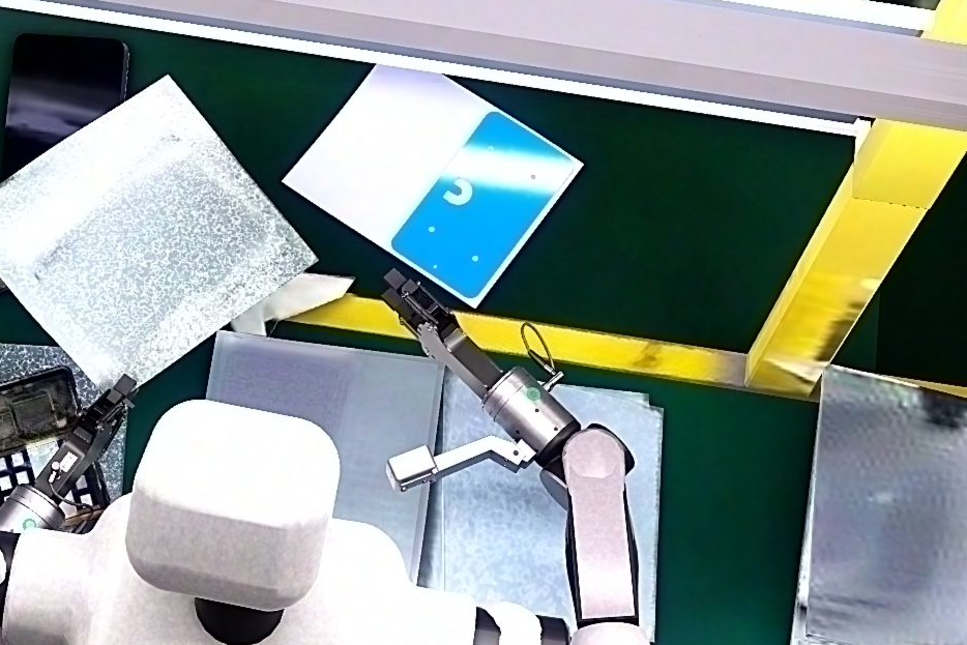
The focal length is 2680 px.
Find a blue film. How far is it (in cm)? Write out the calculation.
Location: (486, 234)
Edges: (442, 174), (523, 234)
Apparent size = sqrt((523 - 442)^2 + (234 - 174)^2) = 101 px
Actual size ≈ 10.9 cm
Distance = focal length * actual size / apparent size = 2680 * 10.9 / 101 = 289.2 cm
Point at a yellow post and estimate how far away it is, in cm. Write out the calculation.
Location: (808, 311)
Edges: (793, 270), (861, 313)
Apparent size = sqrt((861 - 793)^2 + (313 - 270)^2) = 80 px
Actual size ≈ 7.6 cm
Distance = focal length * actual size / apparent size = 2680 * 7.6 / 80 = 254.6 cm
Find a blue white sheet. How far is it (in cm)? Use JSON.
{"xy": [376, 180], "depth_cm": 285.9}
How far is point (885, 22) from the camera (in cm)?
208.4
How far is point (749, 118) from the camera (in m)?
2.346
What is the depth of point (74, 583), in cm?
216.6
